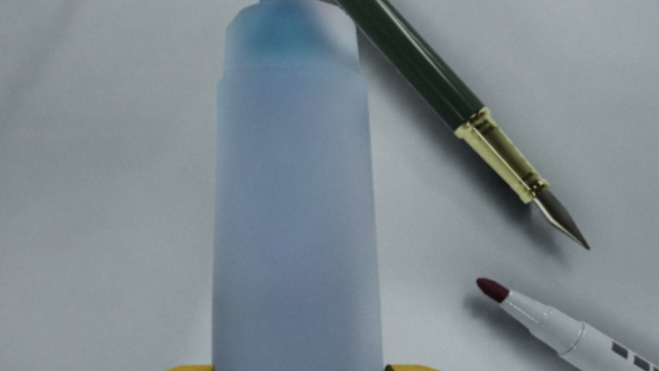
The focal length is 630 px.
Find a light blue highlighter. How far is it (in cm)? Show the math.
Position in the image: (290, 62)
Edge pixels: (212, 287), (379, 287)
Apparent size = 379 - 212 = 167 px
Real size ≈ 2.4 cm
Distance from the camera = focal length · real size / apparent size = 630 · 2.4 / 167 = 9.1 cm
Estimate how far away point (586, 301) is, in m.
0.182
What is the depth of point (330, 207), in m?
0.093
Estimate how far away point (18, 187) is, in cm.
18.9
